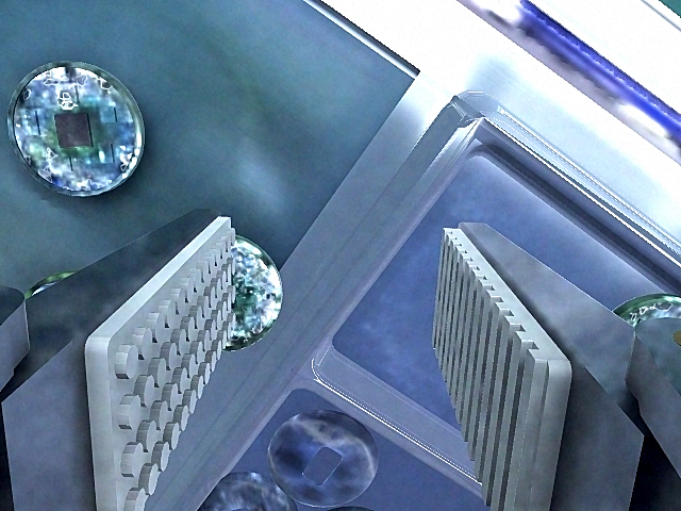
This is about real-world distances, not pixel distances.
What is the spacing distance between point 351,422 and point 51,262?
8.2 centimetres

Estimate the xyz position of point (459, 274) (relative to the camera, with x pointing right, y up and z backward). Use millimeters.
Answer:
(17, -3, -85)

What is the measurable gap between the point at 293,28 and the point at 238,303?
6.2 cm

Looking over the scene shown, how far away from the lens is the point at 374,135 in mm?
129

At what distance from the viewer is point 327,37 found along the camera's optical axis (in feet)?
0.407

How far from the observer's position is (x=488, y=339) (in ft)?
0.222

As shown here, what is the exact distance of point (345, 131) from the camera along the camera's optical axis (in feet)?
0.424

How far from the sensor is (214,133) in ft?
0.425

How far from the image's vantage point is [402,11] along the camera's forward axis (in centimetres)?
12.1

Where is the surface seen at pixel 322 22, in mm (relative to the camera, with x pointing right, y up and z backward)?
(-4, 49, -123)

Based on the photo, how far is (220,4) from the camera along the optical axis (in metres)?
0.123

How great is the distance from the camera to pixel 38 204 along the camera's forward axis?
13.4cm

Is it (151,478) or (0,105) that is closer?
(151,478)

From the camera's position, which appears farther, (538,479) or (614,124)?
(614,124)

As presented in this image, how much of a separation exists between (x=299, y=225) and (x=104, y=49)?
0.056 m

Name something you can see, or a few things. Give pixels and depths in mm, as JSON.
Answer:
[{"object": "round disc", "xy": [283, 457], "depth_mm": 144}]

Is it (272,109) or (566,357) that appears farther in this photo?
(272,109)

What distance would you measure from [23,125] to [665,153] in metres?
0.143
